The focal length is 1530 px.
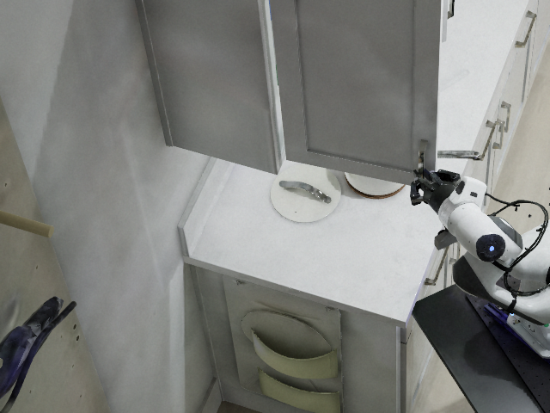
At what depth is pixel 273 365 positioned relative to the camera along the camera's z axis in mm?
4586

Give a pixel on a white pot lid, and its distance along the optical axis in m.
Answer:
[321,197], 4.373 m

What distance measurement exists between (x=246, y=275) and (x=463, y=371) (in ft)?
2.15

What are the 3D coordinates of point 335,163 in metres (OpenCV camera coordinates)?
(0.149, -0.107, 3.772)

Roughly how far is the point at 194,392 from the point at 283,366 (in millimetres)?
393

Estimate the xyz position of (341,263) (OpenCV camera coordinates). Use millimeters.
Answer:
(185, 159, 4268)

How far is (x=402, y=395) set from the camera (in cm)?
466.2

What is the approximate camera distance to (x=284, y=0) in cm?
331.4

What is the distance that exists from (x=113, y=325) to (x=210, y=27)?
889mm

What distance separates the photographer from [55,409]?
3.64 m

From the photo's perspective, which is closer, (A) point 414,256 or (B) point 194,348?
(A) point 414,256

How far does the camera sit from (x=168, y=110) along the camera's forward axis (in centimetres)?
379.6

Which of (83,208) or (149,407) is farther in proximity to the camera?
(149,407)

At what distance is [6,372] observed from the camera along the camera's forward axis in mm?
3097

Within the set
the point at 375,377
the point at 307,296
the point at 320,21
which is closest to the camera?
the point at 320,21

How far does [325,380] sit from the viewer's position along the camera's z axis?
15.382 ft

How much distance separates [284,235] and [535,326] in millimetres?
748

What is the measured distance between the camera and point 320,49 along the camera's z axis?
3432 mm
